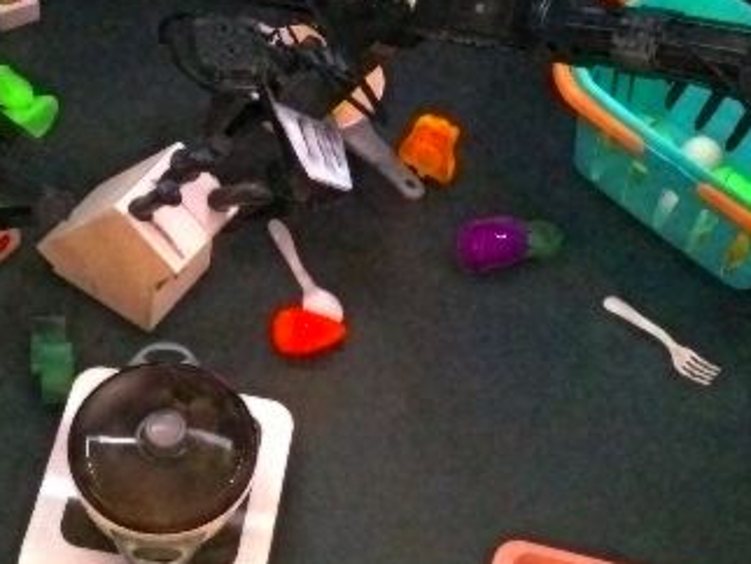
### Would you mind estimating how wide the dark toy pot lid at x=134, y=441 is? Give it in cm. Number only.
11.6

### Tell me which of the dark toy pot lid at x=134, y=441 and the purple toy eggplant is more distant from the lens.
purple toy eggplant

### What distance separates the white knife block at x=94, y=248 from the camera? Give it in cm. Number only.
87.7

